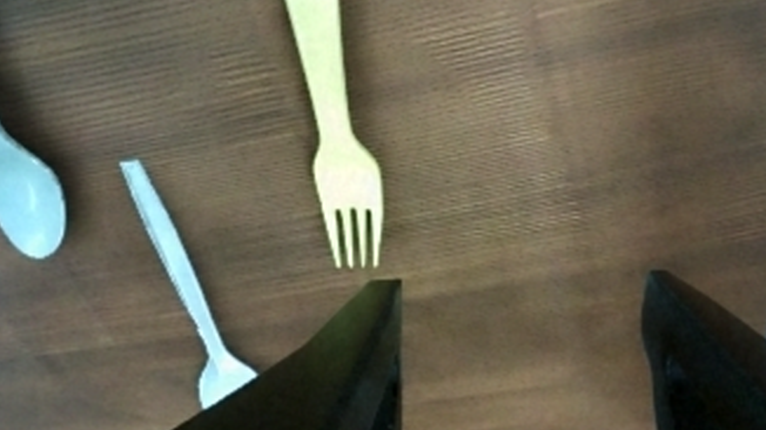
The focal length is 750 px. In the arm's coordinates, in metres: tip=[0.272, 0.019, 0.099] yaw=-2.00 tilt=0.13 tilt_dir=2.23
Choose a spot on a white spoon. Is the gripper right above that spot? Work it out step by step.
White spoon: pixel (226, 377)
Where the gripper would land: (524, 10)
Offset right in the image ≈ -0.136 m
Offset up in the image ≈ -0.184 m
Image right, in the arm's axes = (cos(yaw), sin(yaw)) = (cos(-2.00), sin(-2.00)) = (-0.416, -0.909)
Image up, in the arm's axes = (-sin(yaw), cos(yaw)) = (0.909, -0.416)
Move = offset right · image right + offset up · image up = -0.136 · (-0.416, -0.909) + (-0.184) · (0.909, -0.416) = (-0.111, 0.200) m
Target = tip + move = (0.272, 0.019) + (-0.111, 0.200) = (0.161, 0.219) m
Length of the move = √((-0.111)² + 0.200²) = 0.229 m
Lined up (within 0.02 m)? 0.229 ≥ 0.02, so no
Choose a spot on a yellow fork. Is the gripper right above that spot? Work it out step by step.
Yellow fork: pixel (318, 27)
Where the gripper would land: (524, 10)
Offset right in the image ≈ -0.068 m
Offset up in the image ≈ -0.003 m
Image right, in the arm's axes = (cos(yaw), sin(yaw)) = (cos(-2.00), sin(-2.00)) = (-0.416, -0.909)
Image up, in the arm's axes = (-sin(yaw), cos(yaw)) = (0.909, -0.416)
Move = offset right · image right + offset up · image up = -0.068 · (-0.416, -0.909) + (-0.003) · (0.909, -0.416) = (0.026, 0.063) m
Target = tip + move = (0.272, 0.019) + (0.026, 0.063) = (0.298, 0.082) m
Length of the move = √(0.026² + 0.063²) = 0.068 m
Lined up (within 0.02 m)? 0.068 ≥ 0.02, so no
